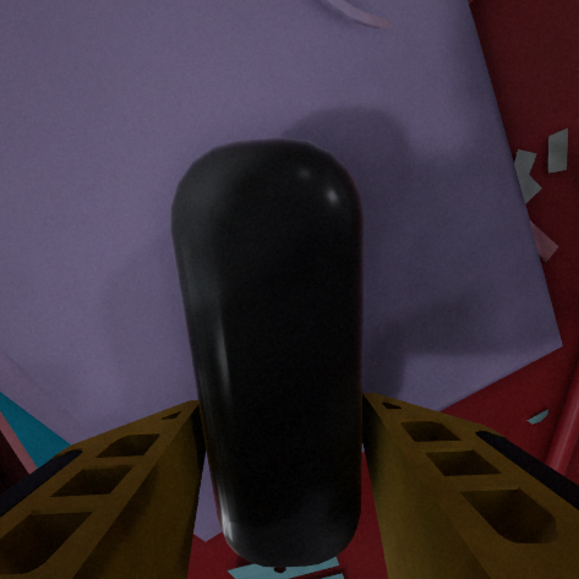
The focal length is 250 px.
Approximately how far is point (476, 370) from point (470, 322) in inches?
1.02

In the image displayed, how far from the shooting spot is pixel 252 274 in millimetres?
57

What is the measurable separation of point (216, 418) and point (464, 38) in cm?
14.0

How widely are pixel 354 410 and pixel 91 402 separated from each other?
121mm

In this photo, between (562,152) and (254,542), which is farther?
(562,152)

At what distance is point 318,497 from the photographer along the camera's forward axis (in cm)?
6.8

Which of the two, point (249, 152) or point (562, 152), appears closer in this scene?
point (249, 152)

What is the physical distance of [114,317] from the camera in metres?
0.107

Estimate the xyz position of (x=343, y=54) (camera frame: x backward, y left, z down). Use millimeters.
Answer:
(-89, -18, -76)

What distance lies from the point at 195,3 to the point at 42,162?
0.076 meters

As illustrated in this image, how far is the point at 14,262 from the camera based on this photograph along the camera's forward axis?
3.98 inches

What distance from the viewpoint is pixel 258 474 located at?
0.220 feet

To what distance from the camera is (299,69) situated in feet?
0.297

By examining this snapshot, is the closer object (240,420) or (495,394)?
(240,420)

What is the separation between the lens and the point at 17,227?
9.9cm

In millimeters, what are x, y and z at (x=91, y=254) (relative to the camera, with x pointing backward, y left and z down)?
(-102, 79, -13)

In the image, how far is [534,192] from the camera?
0.109 metres
